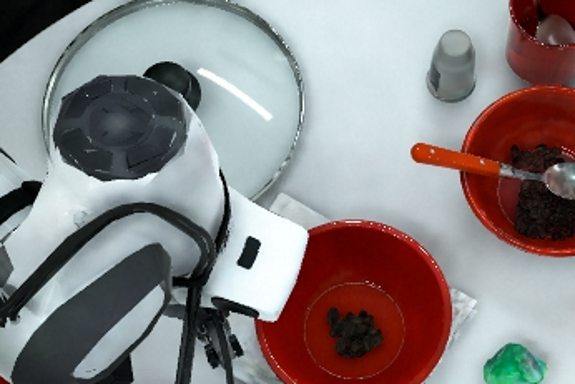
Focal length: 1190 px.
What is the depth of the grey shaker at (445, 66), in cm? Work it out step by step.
Physical span ≈ 4.0 cm
Edges: (430, 66), (474, 66)
Span in pixels = 474 − 430 = 44 px
Distance from the camera = focal length × physical span / span in pixels = 1190 × 4.0 / 44 = 108.2 cm
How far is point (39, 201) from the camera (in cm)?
61.9
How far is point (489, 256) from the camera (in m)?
1.052
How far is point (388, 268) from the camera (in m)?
1.024
